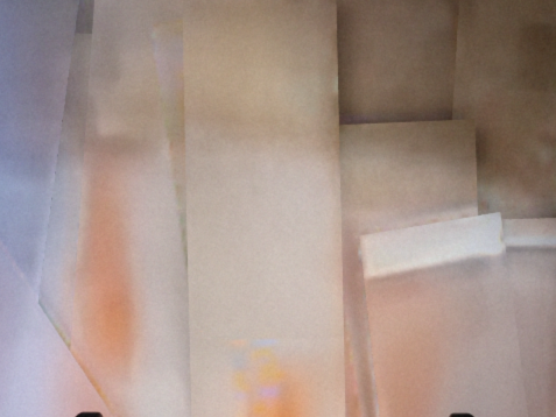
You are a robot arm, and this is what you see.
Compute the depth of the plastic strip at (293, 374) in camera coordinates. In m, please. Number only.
0.190

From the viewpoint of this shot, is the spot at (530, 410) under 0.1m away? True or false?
False.

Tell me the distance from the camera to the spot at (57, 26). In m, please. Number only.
0.191

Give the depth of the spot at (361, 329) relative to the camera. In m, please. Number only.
0.195

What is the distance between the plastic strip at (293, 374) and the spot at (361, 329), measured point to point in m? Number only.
0.025

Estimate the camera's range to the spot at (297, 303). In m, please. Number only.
0.190

